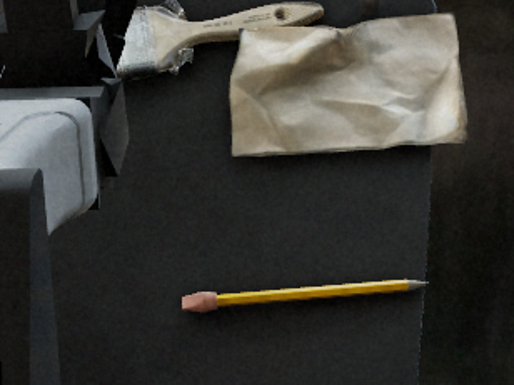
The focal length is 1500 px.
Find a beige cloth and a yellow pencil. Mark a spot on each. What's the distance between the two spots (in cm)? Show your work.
Beige cloth: at (271, 89), depth ~ 106.4 cm
Yellow pencil: at (226, 300), depth ~ 100.0 cm
Difference in the image plane ~ 15.5 cm
Depth difference = 106.4 - 100.0 = 6.4 cm
Distance = sqrt(difference in the image plane**2 + depth difference**2) = sqrt(15.5**2 + 6.4**2) = 16.8 cm
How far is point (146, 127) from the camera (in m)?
1.07
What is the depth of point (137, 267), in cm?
102.4
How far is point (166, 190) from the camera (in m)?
1.05
